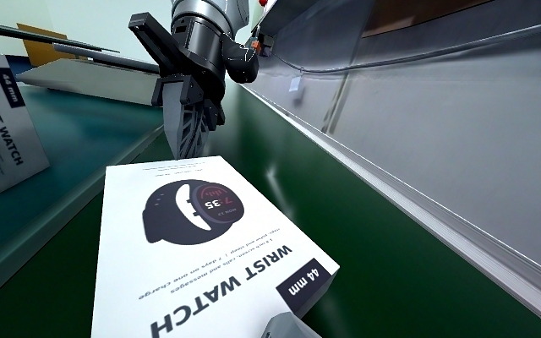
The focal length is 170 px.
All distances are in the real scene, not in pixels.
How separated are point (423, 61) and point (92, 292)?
1.651 ft

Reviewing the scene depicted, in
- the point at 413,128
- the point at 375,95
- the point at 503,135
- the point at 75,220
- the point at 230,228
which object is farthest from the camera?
the point at 375,95

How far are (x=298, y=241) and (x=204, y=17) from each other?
0.835 ft

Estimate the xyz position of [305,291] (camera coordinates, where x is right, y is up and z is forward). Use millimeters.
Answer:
(16, -57, 77)

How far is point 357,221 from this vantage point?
0.213m

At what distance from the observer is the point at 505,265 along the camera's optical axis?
0.185 meters

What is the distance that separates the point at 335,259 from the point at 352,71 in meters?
0.498

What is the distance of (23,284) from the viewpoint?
0.093m

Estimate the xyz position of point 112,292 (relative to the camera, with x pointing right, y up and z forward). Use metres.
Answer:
(-0.061, -0.048, 0.064)

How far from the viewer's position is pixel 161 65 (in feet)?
0.548

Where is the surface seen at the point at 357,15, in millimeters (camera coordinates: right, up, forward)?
(241, 426, 460)

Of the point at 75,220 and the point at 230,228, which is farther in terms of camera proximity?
the point at 75,220

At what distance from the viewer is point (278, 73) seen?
3.543 ft

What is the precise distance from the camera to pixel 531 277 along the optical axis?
0.559ft

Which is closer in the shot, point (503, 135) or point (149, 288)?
point (149, 288)

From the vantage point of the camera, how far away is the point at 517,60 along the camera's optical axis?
7.92 inches

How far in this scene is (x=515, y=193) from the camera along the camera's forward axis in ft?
0.640

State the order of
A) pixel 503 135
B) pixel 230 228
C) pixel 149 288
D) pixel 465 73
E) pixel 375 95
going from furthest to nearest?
pixel 375 95 → pixel 465 73 → pixel 503 135 → pixel 230 228 → pixel 149 288

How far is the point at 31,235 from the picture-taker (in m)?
0.112

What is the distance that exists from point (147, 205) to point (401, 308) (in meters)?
0.201

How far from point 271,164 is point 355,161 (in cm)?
22.0

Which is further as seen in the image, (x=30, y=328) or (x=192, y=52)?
(x=192, y=52)
